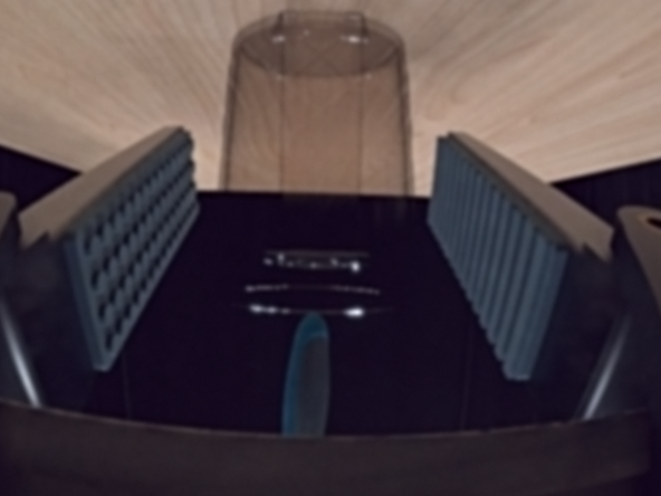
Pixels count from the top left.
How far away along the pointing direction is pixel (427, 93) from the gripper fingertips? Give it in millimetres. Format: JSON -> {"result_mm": 137}
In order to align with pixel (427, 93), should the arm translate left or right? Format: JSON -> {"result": "right"}
